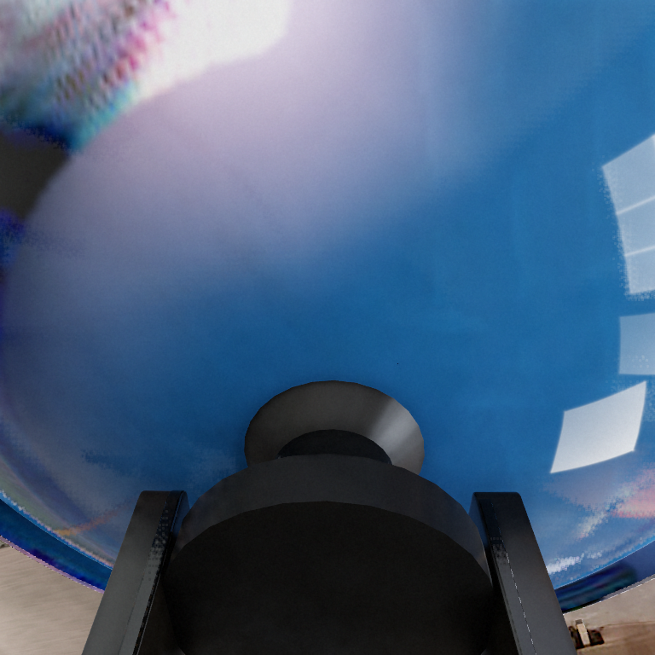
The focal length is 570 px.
Find which of the spot at x=484, y=605 and the spot at x=1, y=340 lies farther from the camera. The spot at x=1, y=340
need distance the spot at x=484, y=605 to the spot at x=490, y=153 About 2.5 inches
Work out how far the spot at x=490, y=153 is from the camera's viewpoint. About 3.5 inches
